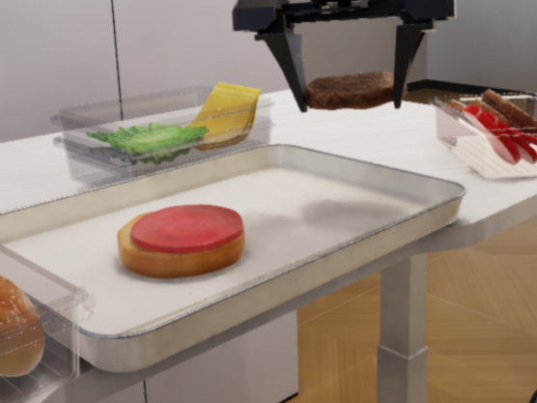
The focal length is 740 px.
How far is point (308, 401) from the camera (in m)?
1.811
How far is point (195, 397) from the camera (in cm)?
159.4
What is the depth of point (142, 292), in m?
0.510
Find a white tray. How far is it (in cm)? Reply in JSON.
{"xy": [365, 184], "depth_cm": 72.8}
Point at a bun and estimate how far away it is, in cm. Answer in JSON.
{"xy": [140, 259], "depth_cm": 53.1}
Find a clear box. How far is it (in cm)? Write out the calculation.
Pixel: (148, 112)
Edges: (68, 134), (271, 100)
Size in the image = sqrt((271 - 68)^2 + (134 - 100)^2) = 206 px
Physical size: about 21.2 cm
Depth = focal length * physical size / size in the image = 740 * 21.2 / 206 = 76.2 cm
